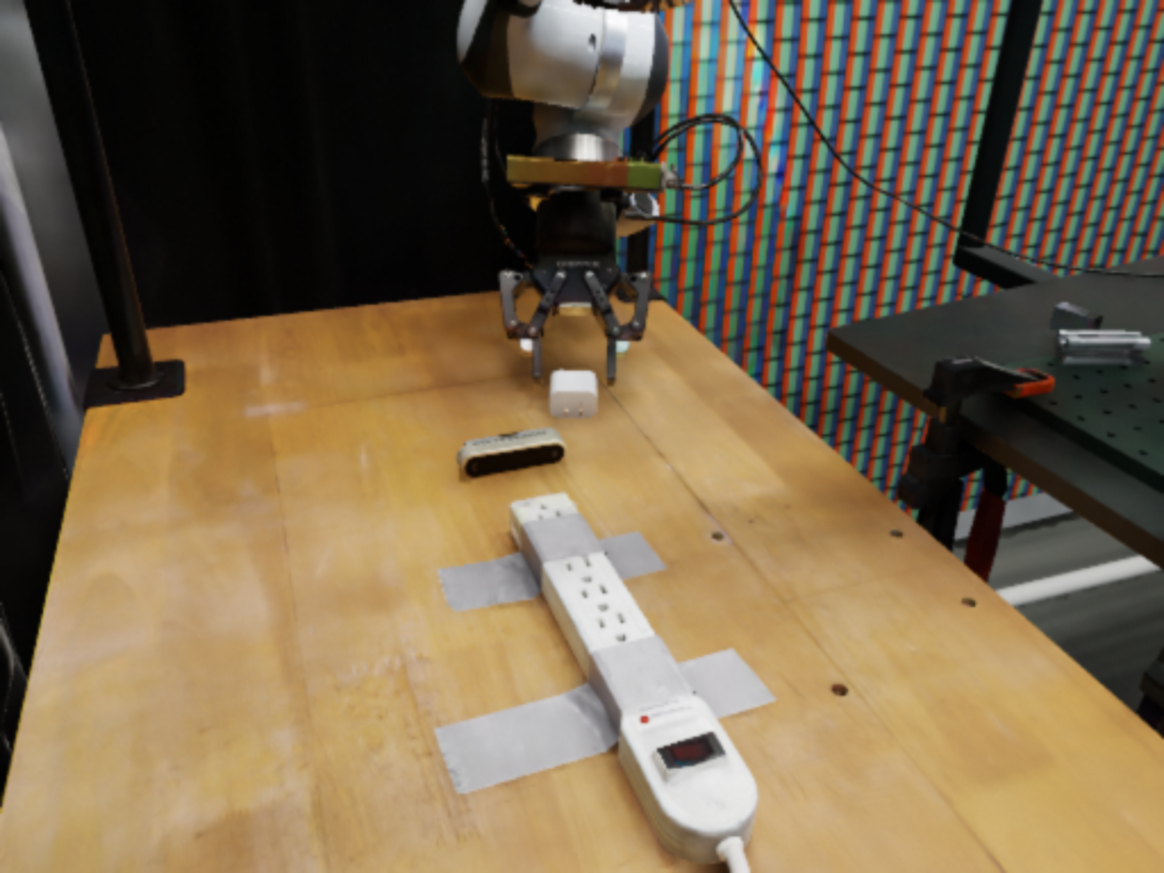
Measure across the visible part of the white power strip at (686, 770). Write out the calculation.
Actual size ≈ 8.4 cm
Opposite edges: (654, 704), (726, 850)
Size in pixels = √((726 − 654)² + (850 − 704)²) = 163 px
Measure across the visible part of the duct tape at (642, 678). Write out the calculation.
Actual size ≈ 18.5 cm
Opposite edges: (441, 748), (740, 659)
Size in pixels = √((740 − 441)² + (748 − 659)²) = 312 px
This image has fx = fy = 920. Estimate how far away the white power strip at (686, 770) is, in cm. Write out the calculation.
Depth = focal length × actual size / size in pixels = 920 × 8.4 / 163 = 47.4 cm
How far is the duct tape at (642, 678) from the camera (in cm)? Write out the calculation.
Depth = focal length × actual size / size in pixels = 920 × 18.5 / 312 = 54.6 cm
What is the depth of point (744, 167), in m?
1.293
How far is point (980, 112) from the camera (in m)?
1.396
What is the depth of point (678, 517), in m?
0.690
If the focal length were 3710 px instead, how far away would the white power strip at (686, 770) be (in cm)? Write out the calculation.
Depth = focal length × actual size / size in pixels = 3710 × 8.4 / 163 = 191.2 cm
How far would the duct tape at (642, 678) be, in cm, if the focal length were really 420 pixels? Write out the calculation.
Depth = focal length × actual size / size in pixels = 420 × 18.5 / 312 = 24.9 cm
